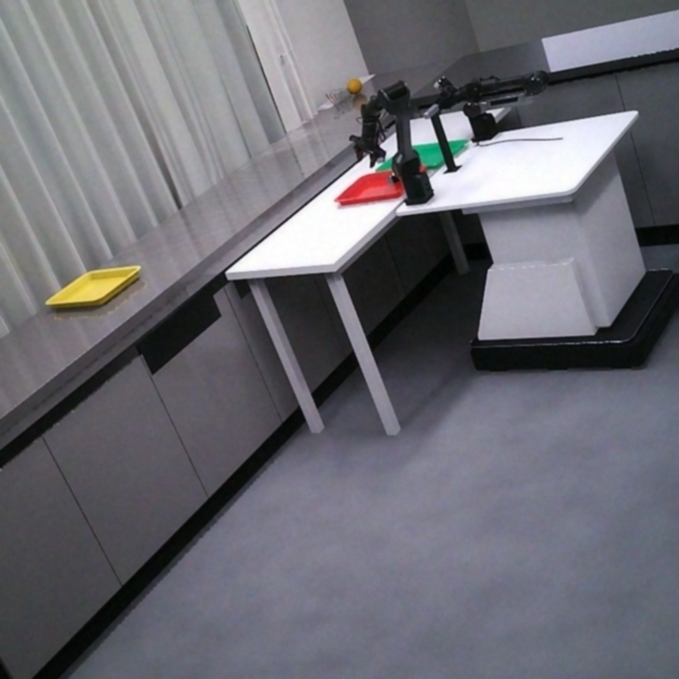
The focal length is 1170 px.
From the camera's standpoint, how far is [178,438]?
406.2 cm

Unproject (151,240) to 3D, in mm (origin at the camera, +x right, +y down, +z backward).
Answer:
(-747, -395, -4633)

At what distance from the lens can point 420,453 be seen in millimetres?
4133

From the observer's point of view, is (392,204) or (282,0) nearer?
(392,204)

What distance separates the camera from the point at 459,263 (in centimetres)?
540.1

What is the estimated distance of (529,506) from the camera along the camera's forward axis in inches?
142.82

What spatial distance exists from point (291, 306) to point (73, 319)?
0.885 m

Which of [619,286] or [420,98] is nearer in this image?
[619,286]

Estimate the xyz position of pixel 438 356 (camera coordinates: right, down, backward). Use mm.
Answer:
(403, 70, -4763)

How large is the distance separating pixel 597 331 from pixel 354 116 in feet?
5.520

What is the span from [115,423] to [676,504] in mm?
1790

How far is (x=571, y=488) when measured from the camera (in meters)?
3.632

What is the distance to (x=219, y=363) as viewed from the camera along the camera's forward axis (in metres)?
4.235

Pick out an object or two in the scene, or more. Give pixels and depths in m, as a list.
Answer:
- yellow tray (92, 283): 4.378 m
- red tray (370, 187): 4.545 m

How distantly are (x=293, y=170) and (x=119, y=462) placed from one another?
5.109 ft

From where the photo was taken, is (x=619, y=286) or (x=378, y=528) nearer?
(x=378, y=528)

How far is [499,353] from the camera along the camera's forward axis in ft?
14.418

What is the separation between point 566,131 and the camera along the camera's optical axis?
4.333m
